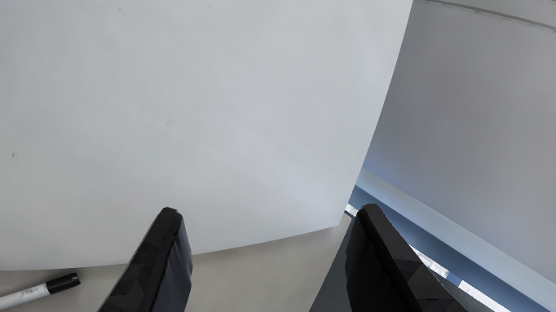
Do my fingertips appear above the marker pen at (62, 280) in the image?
yes

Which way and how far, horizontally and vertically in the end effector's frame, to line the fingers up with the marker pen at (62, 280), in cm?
left 21 centimetres and down 24 centimetres

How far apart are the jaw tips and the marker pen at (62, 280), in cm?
~33 centimetres

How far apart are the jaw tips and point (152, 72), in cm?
~24 centimetres

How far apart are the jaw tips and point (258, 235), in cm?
~39 centimetres

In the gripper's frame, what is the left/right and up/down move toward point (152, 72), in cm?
left 9 centimetres and down 4 centimetres

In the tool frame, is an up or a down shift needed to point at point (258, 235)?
down

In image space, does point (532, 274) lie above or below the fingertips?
below

